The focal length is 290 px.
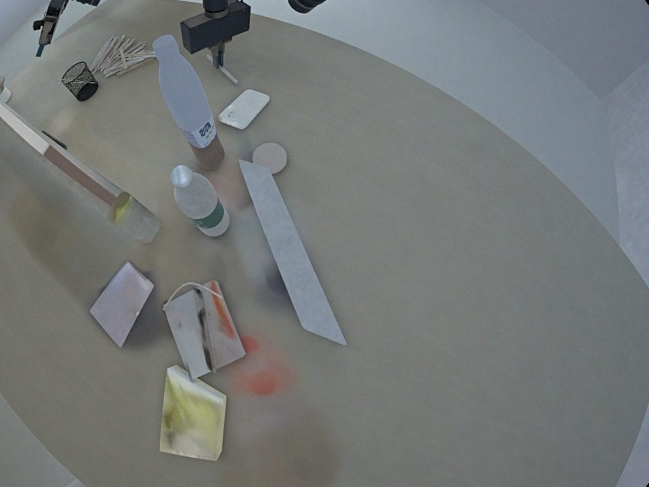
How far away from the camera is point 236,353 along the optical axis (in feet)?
1.503

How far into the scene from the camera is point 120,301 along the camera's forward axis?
0.476 metres

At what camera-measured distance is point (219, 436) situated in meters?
0.411

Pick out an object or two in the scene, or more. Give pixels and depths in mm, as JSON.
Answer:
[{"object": "white rounded slab", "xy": [245, 112], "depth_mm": 603}, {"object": "green label water bottle", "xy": [210, 210], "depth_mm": 419}, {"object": "pale lavender slab", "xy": [121, 292], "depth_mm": 481}, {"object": "pale blue-grey slab", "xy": [319, 316], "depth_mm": 479}, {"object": "yellow packet", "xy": [185, 414], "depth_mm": 408}, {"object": "long narrow bar", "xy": [79, 181], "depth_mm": 310}]

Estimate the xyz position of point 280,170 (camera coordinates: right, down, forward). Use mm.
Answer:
(-91, -152, 580)

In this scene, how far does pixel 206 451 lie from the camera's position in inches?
15.55

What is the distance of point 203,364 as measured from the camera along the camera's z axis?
0.444 meters

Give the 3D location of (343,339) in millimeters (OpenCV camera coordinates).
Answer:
(34, 164, 474)

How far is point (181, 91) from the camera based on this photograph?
334mm

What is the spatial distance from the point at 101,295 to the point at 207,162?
363 millimetres

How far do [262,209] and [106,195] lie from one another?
279 mm

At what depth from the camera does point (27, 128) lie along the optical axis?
0.219 metres

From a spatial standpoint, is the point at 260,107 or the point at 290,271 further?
the point at 260,107

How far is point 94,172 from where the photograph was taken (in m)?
0.405

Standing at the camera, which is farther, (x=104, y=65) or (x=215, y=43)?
(x=104, y=65)

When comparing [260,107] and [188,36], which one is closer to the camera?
[188,36]

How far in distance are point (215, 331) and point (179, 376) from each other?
0.357 feet

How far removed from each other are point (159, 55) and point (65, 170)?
20.8cm
